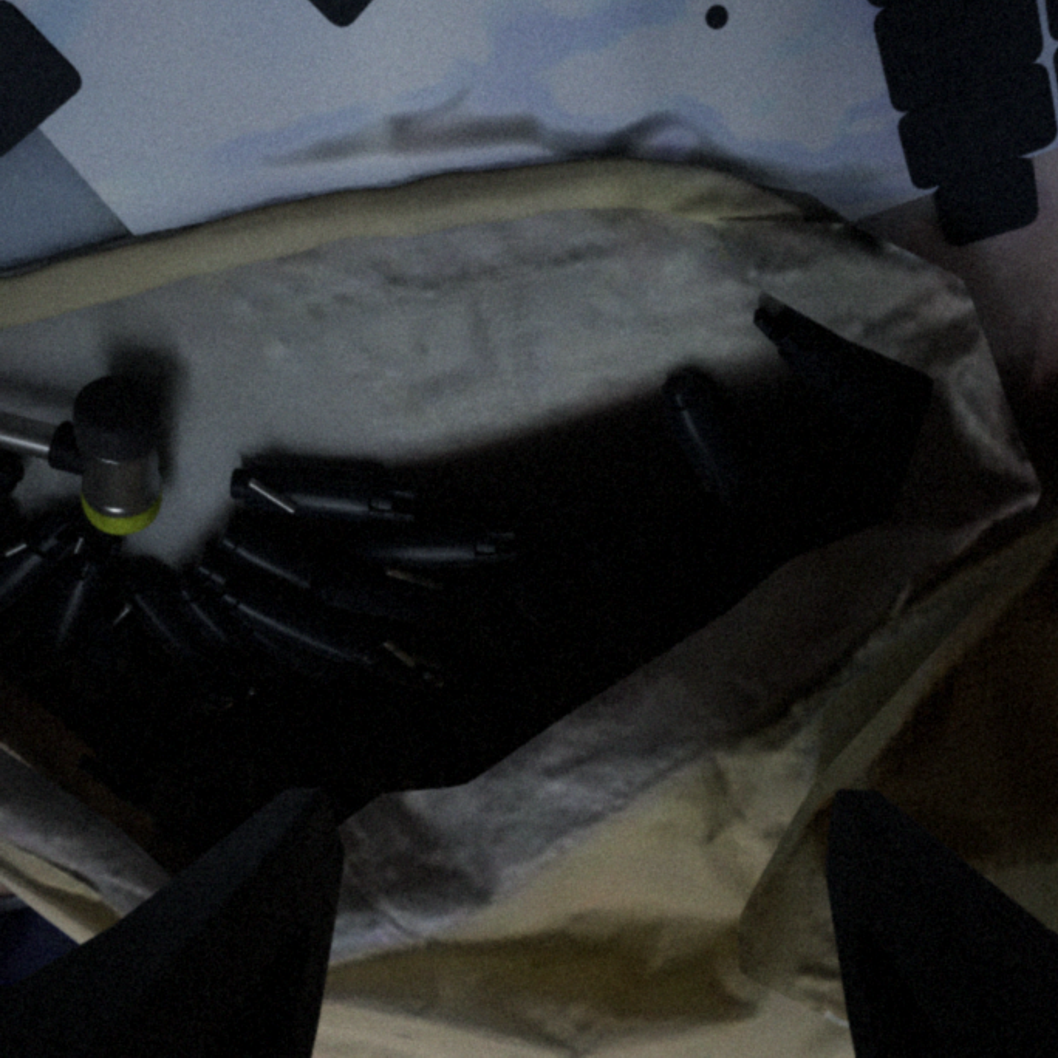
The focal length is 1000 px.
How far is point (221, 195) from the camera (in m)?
0.276
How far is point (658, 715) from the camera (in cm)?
30.0
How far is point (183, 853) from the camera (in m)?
0.543
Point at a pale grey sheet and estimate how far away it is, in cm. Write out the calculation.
Pixel: (50, 183)
Endpoints: (31, 131), (65, 250)
Apparent size = √((65 - 31)² + (250 - 131)²) = 124 px
Actual size ≈ 3.5 cm
Depth = focal length · actual size / apparent size = 1000 · 3.5 / 124 = 28.2 cm
